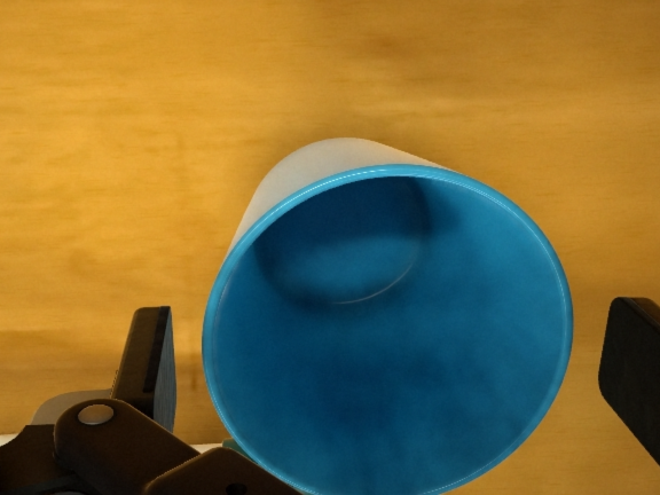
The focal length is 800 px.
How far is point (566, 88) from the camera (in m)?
0.23
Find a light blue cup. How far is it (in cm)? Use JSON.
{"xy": [335, 265], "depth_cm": 24.4}
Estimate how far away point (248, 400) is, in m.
0.18
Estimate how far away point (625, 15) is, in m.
0.23
